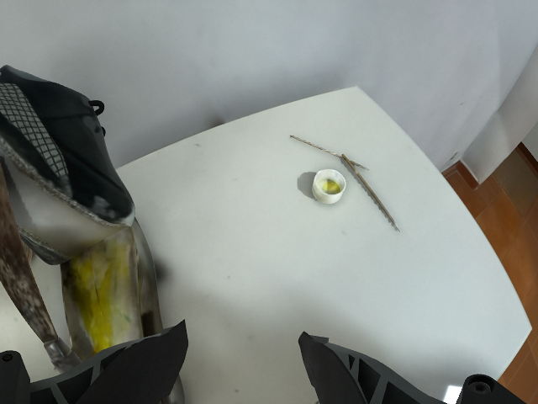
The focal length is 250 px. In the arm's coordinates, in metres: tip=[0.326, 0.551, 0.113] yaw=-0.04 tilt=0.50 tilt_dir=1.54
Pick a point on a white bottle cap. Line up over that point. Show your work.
White bottle cap: pixel (327, 185)
Where the gripper would land: (260, 336)
Gap right in the picture ≈ 0.066 m
Gap up in the picture ≈ 0.143 m
Picture right, in the arm's axes = (cos(yaw), sin(yaw)) = (cos(-0.04), sin(-0.04)) = (0.999, -0.040)
Picture up, in the arm's axes = (-sin(yaw), cos(yaw)) = (0.040, 0.999)
Move = gap right · picture right + gap up · picture up = 0.066 · (0.999, -0.040) + 0.143 · (0.040, 0.999) = (0.072, 0.140) m
Goal = tip + move = (0.326, 0.551) + (0.072, 0.140) = (0.398, 0.691) m
Distance to move = √(0.072² + 0.140²) = 0.157 m
Lined up before the move (within 0.02 m)? 0.157 ≥ 0.02, so no
